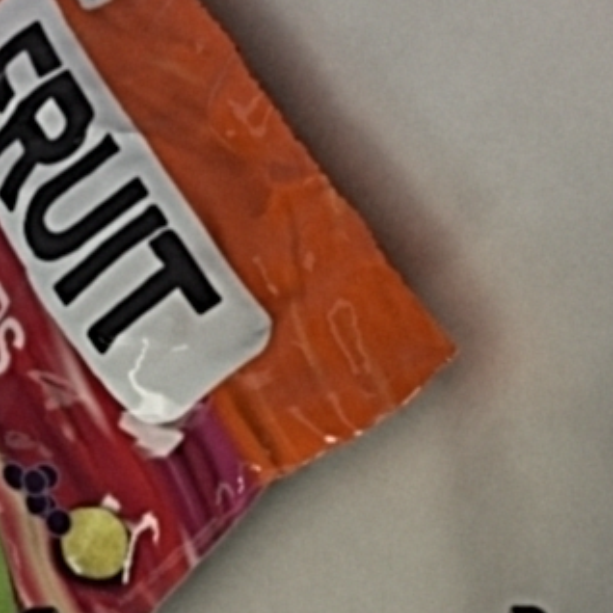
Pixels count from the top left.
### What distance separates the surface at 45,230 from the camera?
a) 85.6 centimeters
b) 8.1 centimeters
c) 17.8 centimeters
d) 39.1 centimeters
c

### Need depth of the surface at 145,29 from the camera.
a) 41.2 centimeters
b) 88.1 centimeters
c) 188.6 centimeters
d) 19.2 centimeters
d

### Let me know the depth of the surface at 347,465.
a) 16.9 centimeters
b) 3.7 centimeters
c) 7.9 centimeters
a

